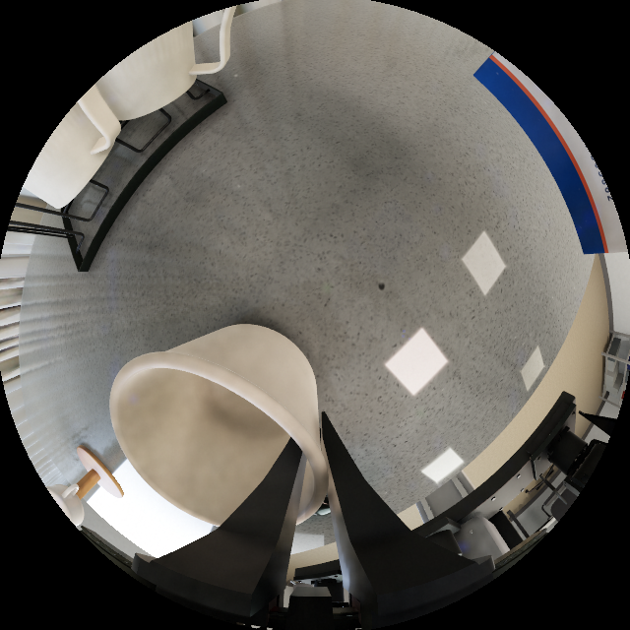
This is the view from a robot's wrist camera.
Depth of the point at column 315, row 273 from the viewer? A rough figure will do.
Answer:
15 centimeters.
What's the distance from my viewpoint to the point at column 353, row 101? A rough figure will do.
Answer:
12 centimeters.
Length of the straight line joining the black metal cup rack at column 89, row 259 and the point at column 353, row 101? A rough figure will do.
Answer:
29 centimeters.
